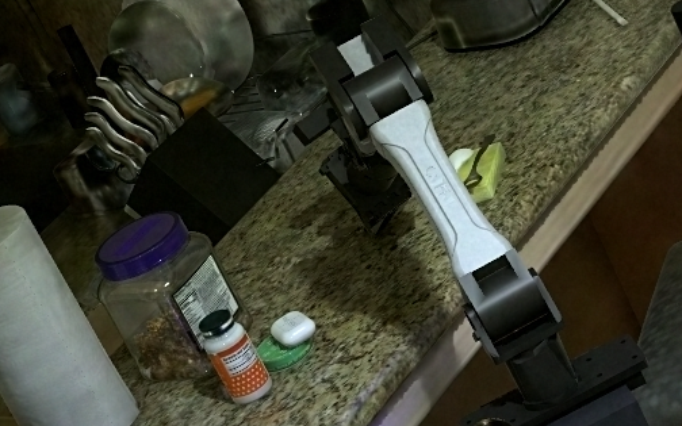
<question>I need to know which is nearer the camera, the white paper towel roll seen at (41, 365) or the knife handle seen at (125, 125). Answer in a sentence.</question>
<answer>The closer one is the white paper towel roll.</answer>
<question>What distance separates the white paper towel roll seen at (41, 365) from the knife handle seen at (125, 125)? Answer in a sentence.</question>
<answer>That's roughly 0.68 meters.</answer>
<question>Find the distance between the spot at (533, 415) and the spot at (537, 190). Answer in a sentence.</question>
<answer>It's about 0.55 meters.</answer>
